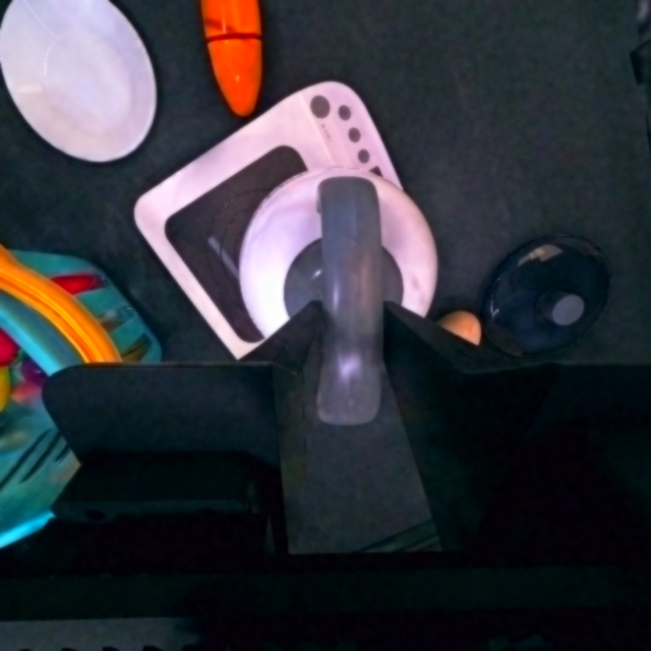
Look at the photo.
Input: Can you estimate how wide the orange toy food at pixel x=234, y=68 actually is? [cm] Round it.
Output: approximately 3 centimetres
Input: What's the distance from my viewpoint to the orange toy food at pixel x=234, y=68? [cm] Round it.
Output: approximately 19 centimetres
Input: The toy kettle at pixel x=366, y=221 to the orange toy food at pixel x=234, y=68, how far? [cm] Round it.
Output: approximately 17 centimetres
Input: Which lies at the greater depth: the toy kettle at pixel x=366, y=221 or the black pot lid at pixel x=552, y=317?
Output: the black pot lid
